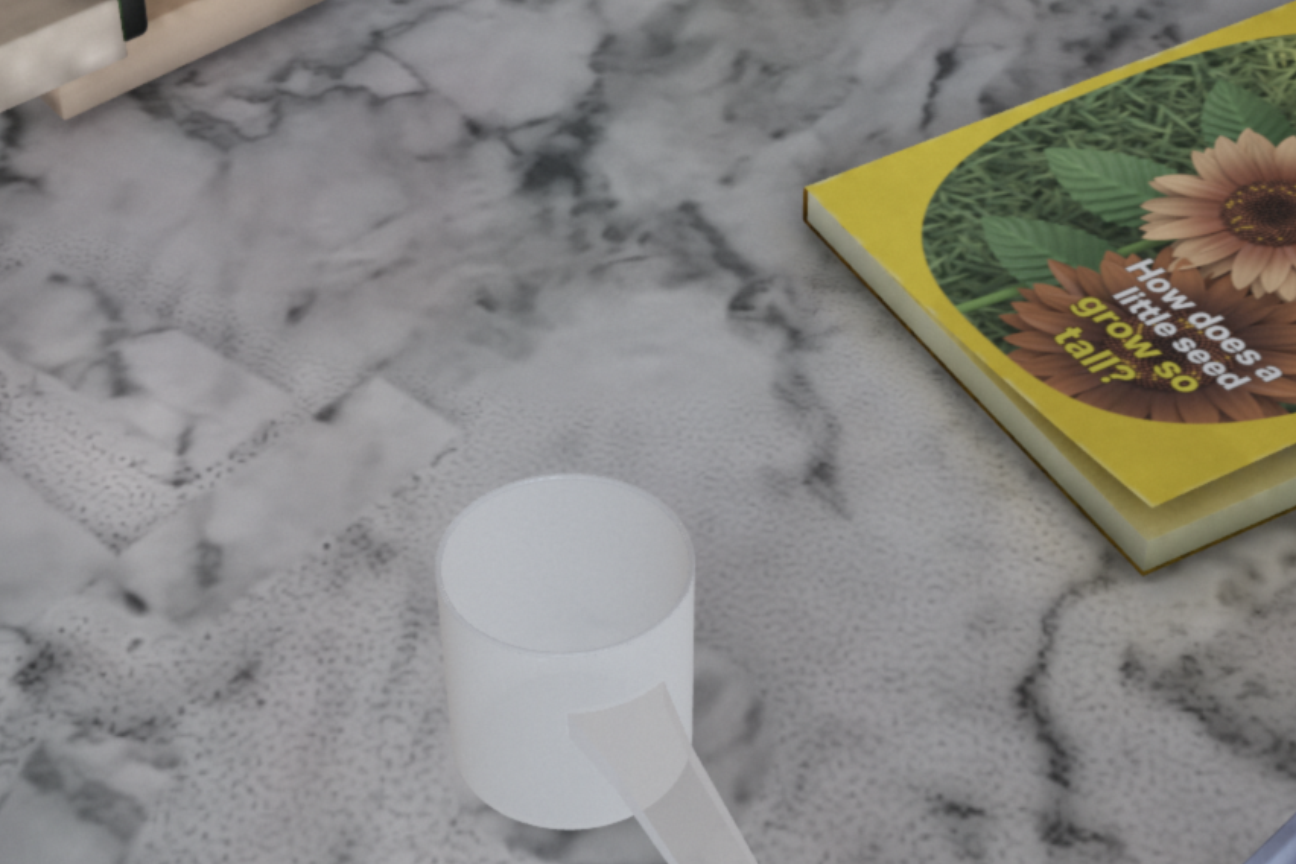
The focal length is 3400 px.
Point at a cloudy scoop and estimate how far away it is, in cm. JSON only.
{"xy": [613, 729], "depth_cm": 59.8}
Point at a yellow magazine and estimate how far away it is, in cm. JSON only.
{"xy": [1185, 373], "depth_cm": 68.5}
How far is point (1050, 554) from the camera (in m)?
0.673
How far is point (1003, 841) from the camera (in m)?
0.622
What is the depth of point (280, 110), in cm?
77.9
